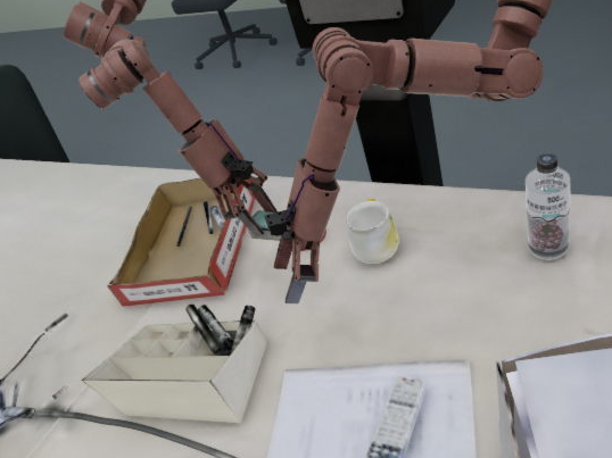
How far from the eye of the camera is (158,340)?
0.961 metres

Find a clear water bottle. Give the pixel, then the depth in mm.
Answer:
[554, 189], 842 mm

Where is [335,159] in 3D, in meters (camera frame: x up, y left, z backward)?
(0.088, -0.037, -0.719)

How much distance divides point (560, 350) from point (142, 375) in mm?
676

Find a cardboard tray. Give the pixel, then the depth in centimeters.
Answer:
(165, 269), 122.6 centimeters

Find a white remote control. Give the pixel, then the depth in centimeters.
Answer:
(399, 399), 79.6 centimeters

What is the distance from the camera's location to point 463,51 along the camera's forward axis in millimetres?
716

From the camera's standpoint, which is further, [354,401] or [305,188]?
[354,401]

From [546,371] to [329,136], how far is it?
365mm

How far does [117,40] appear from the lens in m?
1.069

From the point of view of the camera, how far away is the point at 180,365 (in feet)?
2.963

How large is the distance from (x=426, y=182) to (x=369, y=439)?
2.446ft

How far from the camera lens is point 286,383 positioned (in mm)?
905

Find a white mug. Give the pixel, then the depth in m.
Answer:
(372, 239), 1.011 m

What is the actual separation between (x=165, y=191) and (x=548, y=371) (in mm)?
1046

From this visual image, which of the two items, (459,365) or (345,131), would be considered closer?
(345,131)

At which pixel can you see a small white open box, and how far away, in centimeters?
(156, 360), 90.7 centimeters

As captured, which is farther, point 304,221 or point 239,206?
point 239,206

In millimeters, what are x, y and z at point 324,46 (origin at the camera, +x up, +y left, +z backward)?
(222, -23, -696)

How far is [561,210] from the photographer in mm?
867

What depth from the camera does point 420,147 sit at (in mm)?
1316

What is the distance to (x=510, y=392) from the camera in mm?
605

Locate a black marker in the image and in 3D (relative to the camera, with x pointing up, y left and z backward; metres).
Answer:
(204, 327), at (-0.168, 0.172, -0.960)
